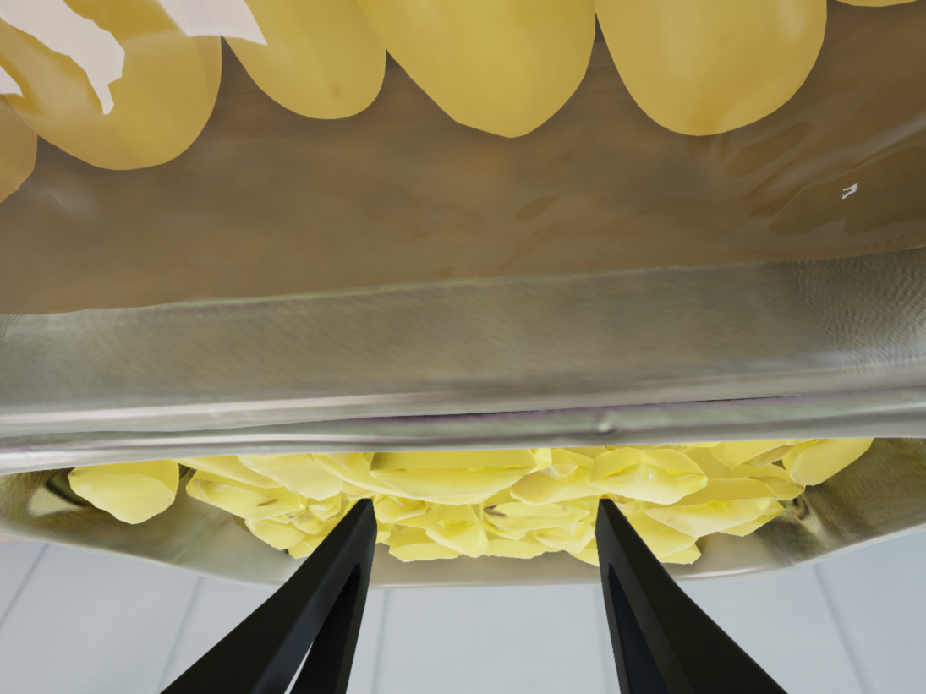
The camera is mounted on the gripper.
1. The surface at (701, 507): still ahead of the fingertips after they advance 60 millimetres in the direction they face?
No
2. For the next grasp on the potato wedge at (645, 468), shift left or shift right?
Right
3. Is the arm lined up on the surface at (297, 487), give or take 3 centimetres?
No
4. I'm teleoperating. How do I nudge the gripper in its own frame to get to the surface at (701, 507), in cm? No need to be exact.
8 centimetres to the right, 4 centimetres down and 3 centimetres forward
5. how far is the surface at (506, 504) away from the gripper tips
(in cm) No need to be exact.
Approx. 8 centimetres
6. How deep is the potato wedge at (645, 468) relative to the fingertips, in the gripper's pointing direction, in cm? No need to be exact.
Approx. 3 centimetres
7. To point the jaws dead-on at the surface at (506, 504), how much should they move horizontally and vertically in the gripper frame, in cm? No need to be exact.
1 centimetre to the right, 6 centimetres down
